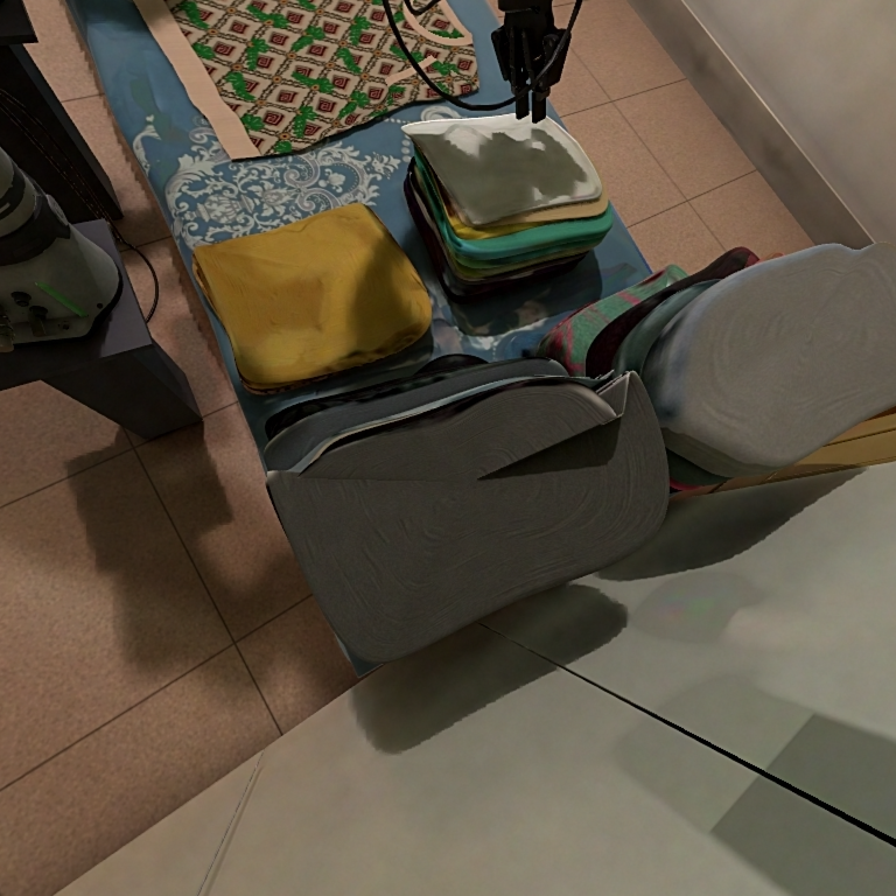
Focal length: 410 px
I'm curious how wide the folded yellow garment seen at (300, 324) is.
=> 30.2 cm
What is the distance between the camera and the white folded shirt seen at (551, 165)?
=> 68.3 cm
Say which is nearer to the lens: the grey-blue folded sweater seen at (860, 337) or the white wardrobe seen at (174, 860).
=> the grey-blue folded sweater
